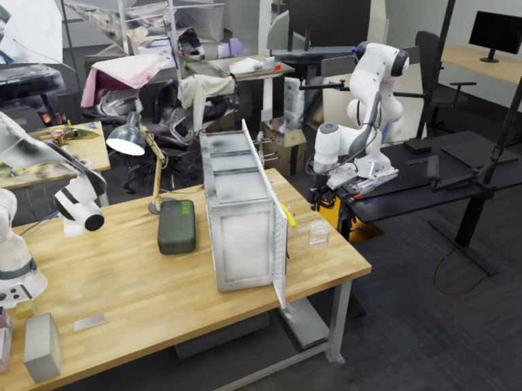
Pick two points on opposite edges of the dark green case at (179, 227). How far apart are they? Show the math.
Actual size ≈ 15.7 cm
Opposite edges: (158, 227), (195, 227)
Size in the image = 195 − 158 = 37 px
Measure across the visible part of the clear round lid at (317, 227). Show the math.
Actual size ≈ 9.1 cm
Opposite edges: (308, 227), (330, 227)
Size in the image = 330 − 308 = 22 px
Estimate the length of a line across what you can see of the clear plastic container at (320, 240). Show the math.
Actual size ≈ 8.3 cm
Opposite edges: (308, 239), (328, 241)
Size in the image = √((328 − 308)² + (241 − 239)²) = 20 px
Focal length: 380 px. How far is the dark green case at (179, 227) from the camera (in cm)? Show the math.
Depth = focal length × actual size ÷ size in the image = 380 × 15.7 ÷ 37 = 161.2 cm
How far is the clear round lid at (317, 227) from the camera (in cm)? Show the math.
Depth = focal length × actual size ÷ size in the image = 380 × 9.1 ÷ 22 = 157.2 cm
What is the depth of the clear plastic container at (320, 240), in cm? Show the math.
Depth = focal length × actual size ÷ size in the image = 380 × 8.3 ÷ 20 = 157.7 cm
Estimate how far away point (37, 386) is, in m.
1.14
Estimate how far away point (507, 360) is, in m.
2.02
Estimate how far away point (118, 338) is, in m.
1.28
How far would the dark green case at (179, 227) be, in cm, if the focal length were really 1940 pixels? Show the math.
Depth = focal length × actual size ÷ size in the image = 1940 × 15.7 ÷ 37 = 823.2 cm
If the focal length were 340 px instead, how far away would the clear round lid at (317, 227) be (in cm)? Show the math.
Depth = focal length × actual size ÷ size in the image = 340 × 9.1 ÷ 22 = 140.6 cm
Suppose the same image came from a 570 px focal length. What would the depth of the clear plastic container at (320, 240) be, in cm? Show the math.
Depth = focal length × actual size ÷ size in the image = 570 × 8.3 ÷ 20 = 236.6 cm
